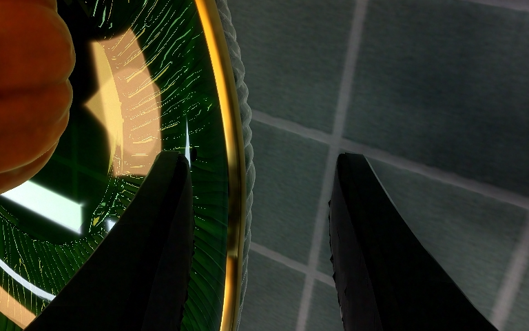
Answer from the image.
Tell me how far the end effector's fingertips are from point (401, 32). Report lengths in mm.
45 millimetres.

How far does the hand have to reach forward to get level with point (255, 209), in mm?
22 millimetres.

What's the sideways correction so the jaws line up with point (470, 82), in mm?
44 millimetres to the right.

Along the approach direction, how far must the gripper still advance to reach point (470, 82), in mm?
12 millimetres.

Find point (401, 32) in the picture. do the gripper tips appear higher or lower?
Lower.

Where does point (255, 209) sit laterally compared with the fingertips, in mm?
2 millimetres to the left.

